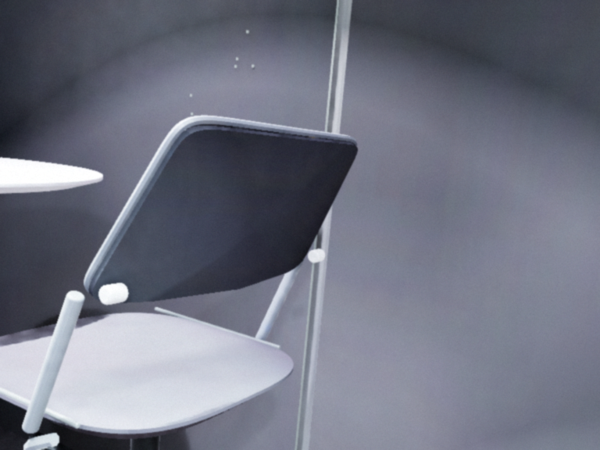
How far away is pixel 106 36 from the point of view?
6.447ft

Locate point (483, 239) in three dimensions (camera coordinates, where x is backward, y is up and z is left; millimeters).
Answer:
(-1368, -32, -407)

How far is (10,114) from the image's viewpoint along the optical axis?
225.4 cm

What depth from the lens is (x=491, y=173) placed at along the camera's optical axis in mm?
1352

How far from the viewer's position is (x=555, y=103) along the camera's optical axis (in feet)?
4.18

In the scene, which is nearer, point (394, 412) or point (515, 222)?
point (515, 222)

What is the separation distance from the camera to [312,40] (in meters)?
1.57

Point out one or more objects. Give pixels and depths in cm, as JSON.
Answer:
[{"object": "chair", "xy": [228, 219], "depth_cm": 84.7}]

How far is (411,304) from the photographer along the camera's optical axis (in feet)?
4.82

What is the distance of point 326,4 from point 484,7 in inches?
15.74

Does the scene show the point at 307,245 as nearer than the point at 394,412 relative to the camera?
Yes

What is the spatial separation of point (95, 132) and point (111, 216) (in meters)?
0.28

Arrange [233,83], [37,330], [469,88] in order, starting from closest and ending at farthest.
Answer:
[37,330], [469,88], [233,83]

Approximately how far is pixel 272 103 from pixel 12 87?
1150 millimetres

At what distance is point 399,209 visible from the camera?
1.47m

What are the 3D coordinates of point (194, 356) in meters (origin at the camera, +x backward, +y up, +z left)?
(-1.109, -0.236, 0.188)

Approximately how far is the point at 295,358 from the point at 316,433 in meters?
0.20

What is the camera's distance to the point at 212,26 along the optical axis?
173.6cm
